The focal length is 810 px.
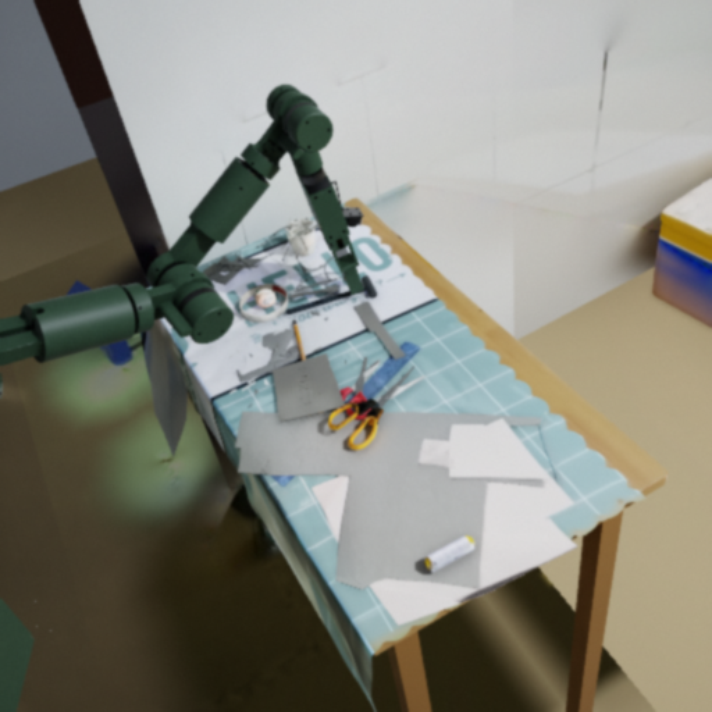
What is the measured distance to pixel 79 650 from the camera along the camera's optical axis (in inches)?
75.45

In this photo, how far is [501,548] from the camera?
1.023 meters

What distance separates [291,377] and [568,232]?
4.238 ft

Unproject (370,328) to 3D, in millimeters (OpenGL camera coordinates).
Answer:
(24, 45, -1354)

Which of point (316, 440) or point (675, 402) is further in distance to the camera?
point (675, 402)

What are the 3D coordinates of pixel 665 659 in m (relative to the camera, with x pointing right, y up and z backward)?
(0.653, -0.641, -1.713)

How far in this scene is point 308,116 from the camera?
3.523ft

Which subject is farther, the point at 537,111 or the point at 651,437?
the point at 651,437

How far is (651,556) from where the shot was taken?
1888 mm

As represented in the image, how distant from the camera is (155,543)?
83.01 inches

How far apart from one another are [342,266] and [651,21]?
122.1 cm

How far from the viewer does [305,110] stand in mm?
1085

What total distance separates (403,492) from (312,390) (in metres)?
0.243

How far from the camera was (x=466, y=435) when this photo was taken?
1.159m

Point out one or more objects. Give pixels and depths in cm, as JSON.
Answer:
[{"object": "white paper sheet", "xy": [490, 455], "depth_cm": 112.8}, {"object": "large grey sheet", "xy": [388, 533], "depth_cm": 106.2}, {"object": "large white paper", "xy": [505, 566], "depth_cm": 100.4}, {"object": "orange-handled scissors", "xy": [377, 412], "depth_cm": 119.7}, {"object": "blue ruler", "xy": [374, 388], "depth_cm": 125.5}, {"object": "long grey strip", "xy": [366, 319], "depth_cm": 137.4}]

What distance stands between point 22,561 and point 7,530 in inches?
4.97

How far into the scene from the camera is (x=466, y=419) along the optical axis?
118.4 cm

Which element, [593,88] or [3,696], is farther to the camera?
[593,88]
